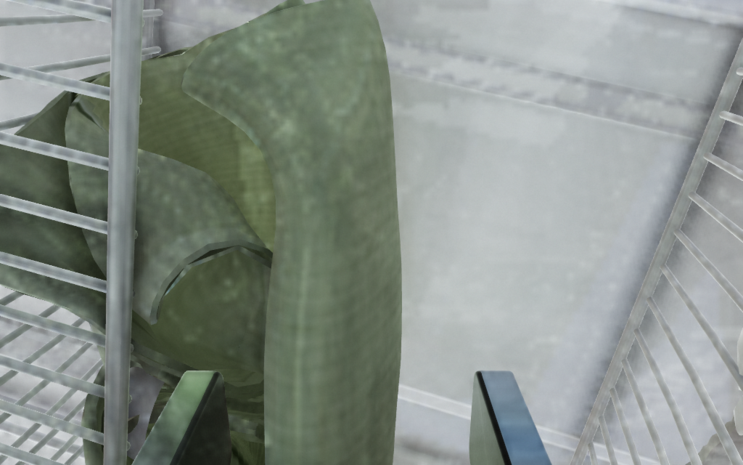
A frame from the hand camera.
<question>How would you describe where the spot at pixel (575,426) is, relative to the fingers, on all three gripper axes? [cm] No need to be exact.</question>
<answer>right 9 cm, down 8 cm, forward 10 cm</answer>
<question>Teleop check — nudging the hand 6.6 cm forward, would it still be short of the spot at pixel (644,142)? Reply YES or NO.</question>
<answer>YES</answer>
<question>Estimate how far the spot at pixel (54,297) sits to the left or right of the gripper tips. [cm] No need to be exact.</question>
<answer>left 6 cm</answer>
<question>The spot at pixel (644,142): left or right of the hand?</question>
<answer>right</answer>
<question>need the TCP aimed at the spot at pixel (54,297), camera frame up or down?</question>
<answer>up</answer>
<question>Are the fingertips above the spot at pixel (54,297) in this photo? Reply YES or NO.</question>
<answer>NO</answer>
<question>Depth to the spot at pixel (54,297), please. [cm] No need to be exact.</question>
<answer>12 cm</answer>
